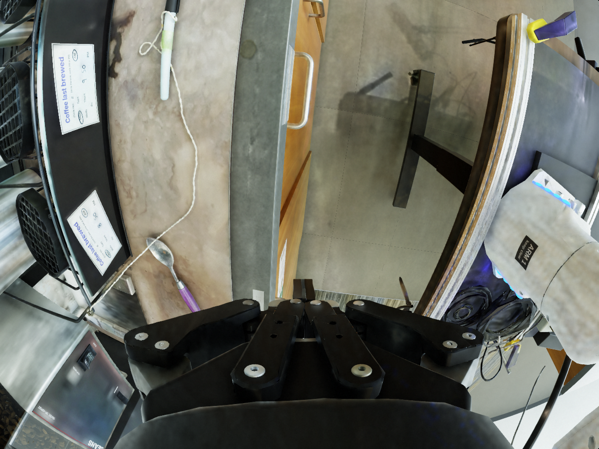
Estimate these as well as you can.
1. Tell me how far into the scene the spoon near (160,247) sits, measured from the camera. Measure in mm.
305 mm
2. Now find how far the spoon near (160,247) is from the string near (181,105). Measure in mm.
185 mm
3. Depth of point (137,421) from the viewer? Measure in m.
0.348 m
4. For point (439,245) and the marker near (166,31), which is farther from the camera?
point (439,245)
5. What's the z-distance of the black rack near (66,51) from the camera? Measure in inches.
5.2 in
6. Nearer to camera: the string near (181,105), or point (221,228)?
the string near (181,105)
